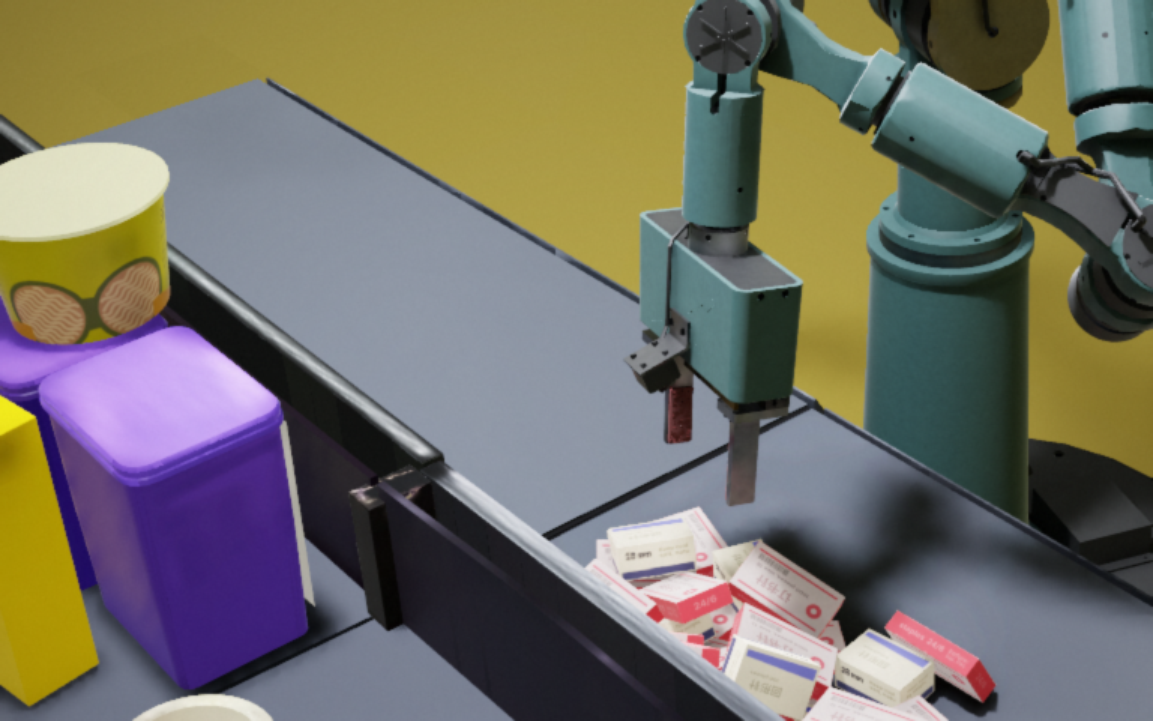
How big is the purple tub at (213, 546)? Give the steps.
Real span ≈ 23.3 cm
Edge pixels: (139, 338), (243, 663)
Apparent span = sqrt((243 - 139)^2 + (663 - 338)^2) = 341 px
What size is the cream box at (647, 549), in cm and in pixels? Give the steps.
Real span ≈ 5.7 cm
Edge pixels: (611, 556), (693, 542)
Apparent span = sqrt((693 - 611)^2 + (556 - 542)^2) = 83 px
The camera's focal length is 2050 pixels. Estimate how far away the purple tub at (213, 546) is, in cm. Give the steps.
Distance from the camera = focal length * real span / apparent span = 2050 * 23.3 / 341 = 140.1 cm
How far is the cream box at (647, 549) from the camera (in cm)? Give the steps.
Distance from the camera = focal length * real span / apparent span = 2050 * 5.7 / 83 = 140.8 cm
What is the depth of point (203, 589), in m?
1.354
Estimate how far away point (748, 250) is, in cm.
127.5
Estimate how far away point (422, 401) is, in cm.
167.3
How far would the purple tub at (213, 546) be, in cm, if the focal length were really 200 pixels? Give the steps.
Distance from the camera = focal length * real span / apparent span = 200 * 23.3 / 341 = 13.7 cm
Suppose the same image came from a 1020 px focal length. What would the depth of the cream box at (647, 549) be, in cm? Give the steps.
Distance from the camera = focal length * real span / apparent span = 1020 * 5.7 / 83 = 70.0 cm
